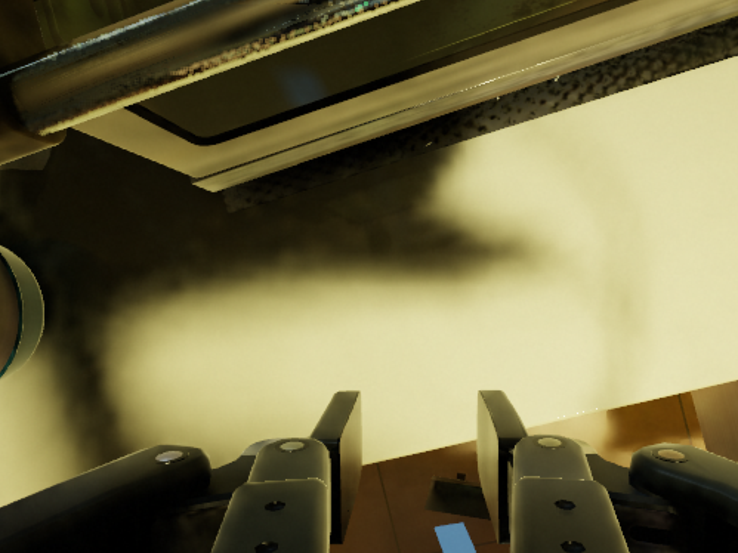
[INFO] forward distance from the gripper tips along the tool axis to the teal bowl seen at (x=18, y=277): 22.1 cm
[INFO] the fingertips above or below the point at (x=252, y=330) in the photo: Below
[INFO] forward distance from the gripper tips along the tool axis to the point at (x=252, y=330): 23.2 cm
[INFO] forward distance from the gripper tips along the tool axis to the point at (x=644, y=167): 20.9 cm
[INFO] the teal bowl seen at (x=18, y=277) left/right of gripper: Left
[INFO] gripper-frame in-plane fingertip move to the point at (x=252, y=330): 11.6 cm left / 1.5 cm down
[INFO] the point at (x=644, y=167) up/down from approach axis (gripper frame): 9.1 cm up
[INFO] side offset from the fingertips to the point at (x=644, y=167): 13.7 cm right
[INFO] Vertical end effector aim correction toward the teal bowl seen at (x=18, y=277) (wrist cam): Up
